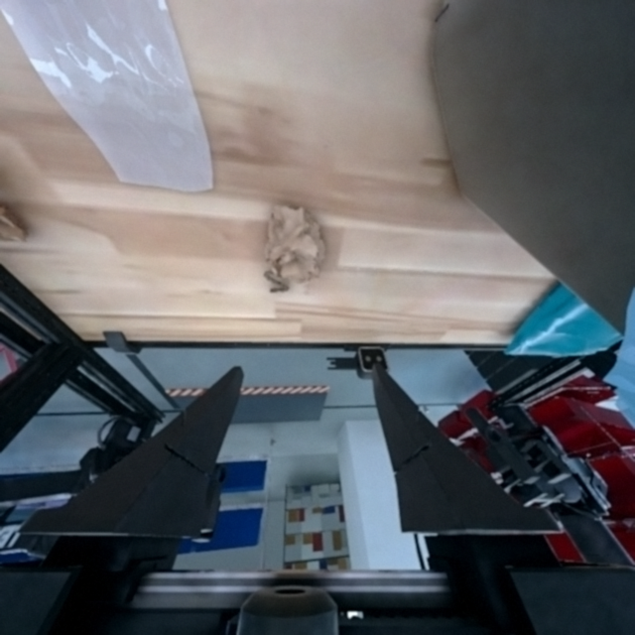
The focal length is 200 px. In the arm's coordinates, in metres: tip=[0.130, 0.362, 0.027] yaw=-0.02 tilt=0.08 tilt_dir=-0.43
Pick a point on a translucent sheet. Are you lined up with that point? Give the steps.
Translucent sheet: at (94, 42)
Where the gripper would land: (302, 271)
Offset right in the picture ≈ -0.110 m
Offset up in the picture ≈ 0.140 m
Picture right, in the arm's axes = (cos(yaw), sin(yaw)) = (cos(-0.02), sin(-0.02)) = (1.000, -0.020)
Picture up, in the arm's axes = (-sin(yaw), cos(yaw)) = (0.020, 1.000)
Move = offset right × picture right + offset up × picture up = -0.110 × (1.000, -0.020) + 0.140 × (0.020, 1.000) = (-0.107, 0.142) m
New position = tip + move = (0.130, 0.362) + (-0.107, 0.142) = (0.023, 0.504) m
Length of the move = √((-0.107)² + 0.142²) = 0.178 m
Lined up (within 0.02 m)? 0.178 ≥ 0.02, so no
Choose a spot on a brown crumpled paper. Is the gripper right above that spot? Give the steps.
Brown crumpled paper: at (299, 241)
Where the gripper would land: (302, 271)
Offset right in the picture ≈ -0.002 m
Offset up in the picture ≈ 0.034 m
Picture right, in the arm's axes = (cos(yaw), sin(yaw)) = (cos(-0.02), sin(-0.02)) = (1.000, -0.020)
Picture up, in the arm's axes = (-sin(yaw), cos(yaw)) = (0.020, 1.000)
Move = offset right × picture right + offset up × picture up = -0.002 × (1.000, -0.020) + 0.034 × (0.020, 1.000) = (-0.001, 0.034) m
New position = tip + move = (0.130, 0.362) + (-0.001, 0.034) = (0.129, 0.396) m
Length of the move = √((-0.001)² + 0.034²) = 0.034 m
Lined up (within 0.02 m)? 0.034 ≥ 0.02, so no
